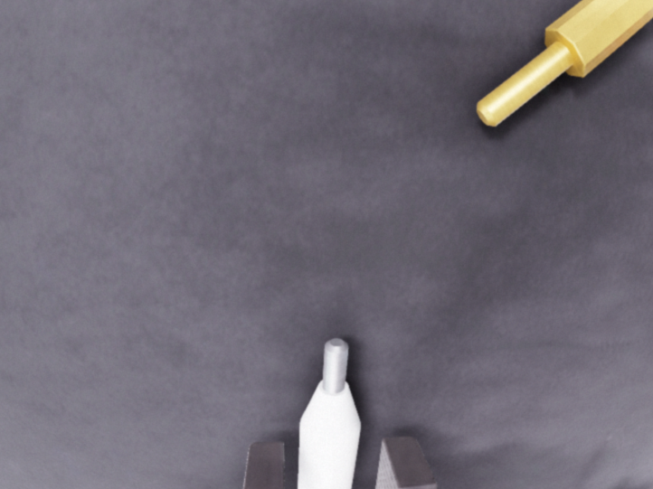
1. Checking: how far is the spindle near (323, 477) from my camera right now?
95 millimeters
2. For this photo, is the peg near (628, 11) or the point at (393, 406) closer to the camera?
the peg near (628, 11)
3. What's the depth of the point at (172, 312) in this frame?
89 millimeters
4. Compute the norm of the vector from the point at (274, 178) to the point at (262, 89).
16 millimeters
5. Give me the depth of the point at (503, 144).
82 millimeters
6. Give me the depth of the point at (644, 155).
86 millimeters
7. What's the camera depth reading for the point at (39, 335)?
89 millimeters
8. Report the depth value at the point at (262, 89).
74 millimeters
